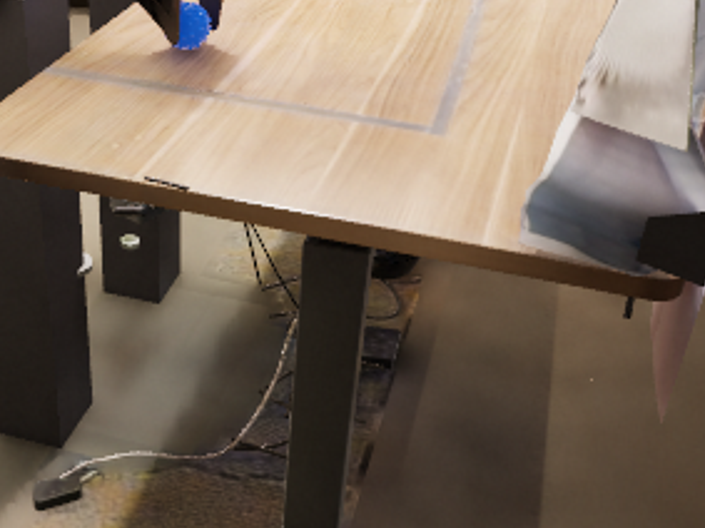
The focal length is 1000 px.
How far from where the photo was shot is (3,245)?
1.624 meters

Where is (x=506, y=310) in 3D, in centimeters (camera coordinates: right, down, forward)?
(35.6, 10.6, 238.1)

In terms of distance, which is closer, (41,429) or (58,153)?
(58,153)

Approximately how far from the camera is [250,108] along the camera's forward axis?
3.730 ft

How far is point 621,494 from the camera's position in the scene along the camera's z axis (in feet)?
6.276

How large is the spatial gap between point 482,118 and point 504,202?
0.651 ft

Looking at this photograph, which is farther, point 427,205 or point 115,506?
point 115,506

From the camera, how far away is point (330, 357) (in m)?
1.064

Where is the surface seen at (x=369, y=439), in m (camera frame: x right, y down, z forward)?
(0.031, 0.340, 1.965)

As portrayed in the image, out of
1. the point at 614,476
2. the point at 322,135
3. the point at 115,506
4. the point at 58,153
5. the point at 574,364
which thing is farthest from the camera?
the point at 574,364

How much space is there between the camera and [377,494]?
6.054 ft

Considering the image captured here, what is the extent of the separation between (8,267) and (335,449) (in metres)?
0.789

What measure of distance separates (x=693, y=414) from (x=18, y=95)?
1.557m

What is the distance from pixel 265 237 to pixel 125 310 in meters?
0.462

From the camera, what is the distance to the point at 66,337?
1.771 meters

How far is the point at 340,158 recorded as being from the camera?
104.9 centimetres

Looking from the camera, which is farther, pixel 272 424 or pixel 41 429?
pixel 272 424

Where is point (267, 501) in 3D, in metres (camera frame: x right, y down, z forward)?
(-0.153, 0.426, 1.801)

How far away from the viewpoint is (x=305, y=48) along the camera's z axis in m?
1.309

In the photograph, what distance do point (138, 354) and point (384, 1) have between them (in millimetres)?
988

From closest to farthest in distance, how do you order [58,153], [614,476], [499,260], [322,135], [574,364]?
[499,260] → [58,153] → [322,135] → [614,476] → [574,364]

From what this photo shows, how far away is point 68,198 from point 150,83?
1.827ft

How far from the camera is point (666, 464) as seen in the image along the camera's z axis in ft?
6.540
